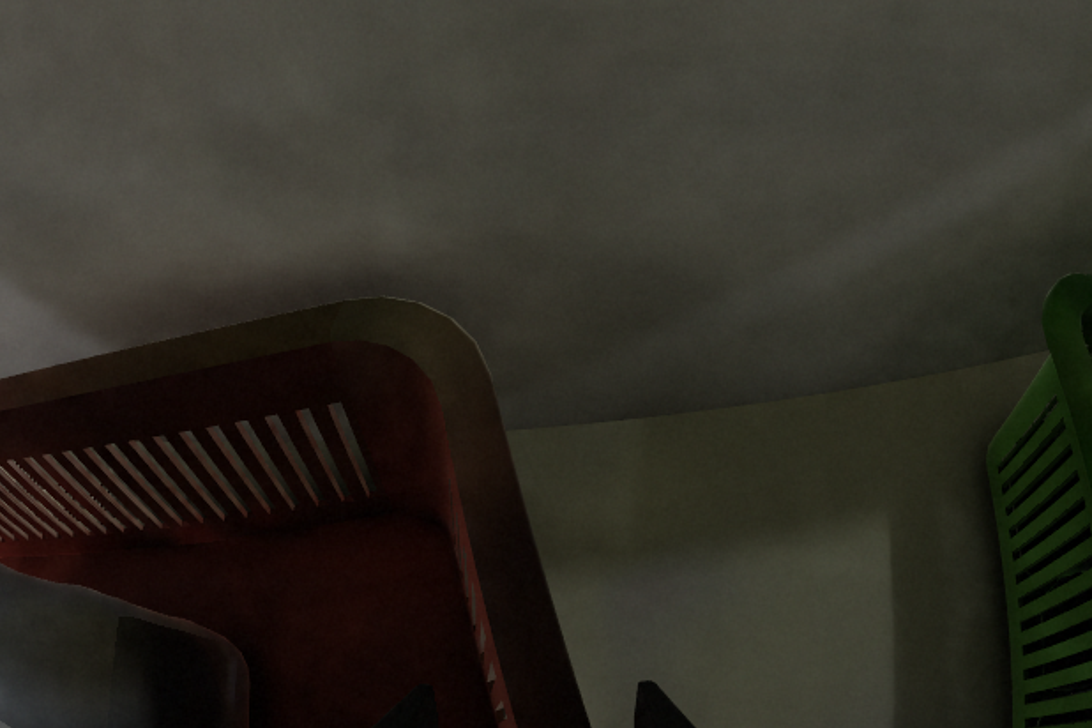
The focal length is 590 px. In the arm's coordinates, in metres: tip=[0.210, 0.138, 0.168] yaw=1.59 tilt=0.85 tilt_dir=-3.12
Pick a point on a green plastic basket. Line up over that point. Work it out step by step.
Green plastic basket: pixel (1085, 412)
Where the gripper would land: (541, 709)
Offset right in the image ≈ 0.172 m
Offset up in the image ≈ 0.055 m
Image right, in the arm's axes = (cos(yaw), sin(yaw)) = (cos(1.59), sin(1.59)) = (-0.019, 1.000)
Image up, in the arm's axes = (-sin(yaw), cos(yaw)) = (-1.000, -0.019)
Move = offset right × image right + offset up × image up = 0.172 × (-0.019, 1.000) + 0.055 × (-1.000, -0.019) = (-0.058, 0.171) m
Target = tip + move = (0.210, 0.138) + (-0.058, 0.171) = (0.152, 0.309) m
Length of the move = √((-0.058)² + 0.171²) = 0.181 m
Already lined up (within 0.02 m)? 0.181 ≥ 0.02, so no
